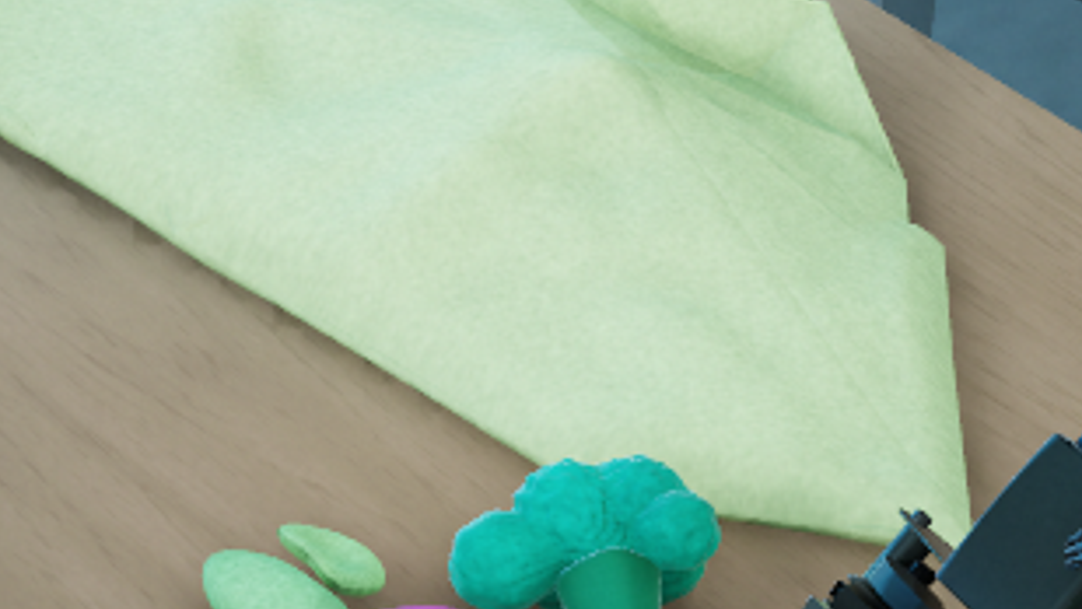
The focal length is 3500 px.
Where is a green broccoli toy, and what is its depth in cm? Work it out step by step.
Pixel: (576, 516)
Edges: (515, 505), (682, 595)
Span in pixels = sqrt((682 - 515)^2 + (595 - 505)^2) = 190 px
True span: about 4.2 cm
Depth = focal length * true span / span in pixels = 3500 * 4.2 / 190 = 77.4 cm
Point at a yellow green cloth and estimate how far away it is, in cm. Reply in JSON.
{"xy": [583, 201], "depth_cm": 86.6}
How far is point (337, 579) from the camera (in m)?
0.76
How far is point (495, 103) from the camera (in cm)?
88.4
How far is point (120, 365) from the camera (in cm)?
85.3
